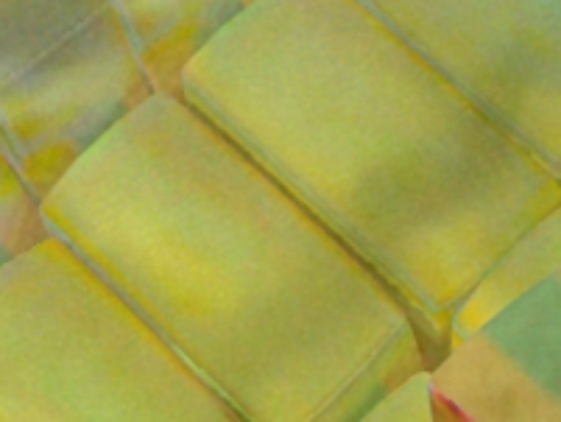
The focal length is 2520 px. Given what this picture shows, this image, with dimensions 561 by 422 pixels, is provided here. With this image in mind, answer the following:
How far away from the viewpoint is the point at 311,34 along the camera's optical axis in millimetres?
494

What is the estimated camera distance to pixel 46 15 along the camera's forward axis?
1.648 feet

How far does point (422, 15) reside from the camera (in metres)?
0.493

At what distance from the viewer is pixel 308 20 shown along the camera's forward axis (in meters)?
0.496

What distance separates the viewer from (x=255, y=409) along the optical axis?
0.470 meters

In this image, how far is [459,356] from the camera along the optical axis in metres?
0.351

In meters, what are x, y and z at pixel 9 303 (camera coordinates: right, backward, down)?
(-0.051, -0.480, 0.017)

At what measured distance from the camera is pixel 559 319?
35.3 cm

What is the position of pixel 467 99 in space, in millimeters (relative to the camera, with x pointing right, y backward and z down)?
(36, -489, -22)

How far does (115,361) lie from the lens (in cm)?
47.3

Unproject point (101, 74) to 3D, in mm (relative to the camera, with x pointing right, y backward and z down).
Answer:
(-36, -516, -28)

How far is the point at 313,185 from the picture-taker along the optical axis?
1.584 ft
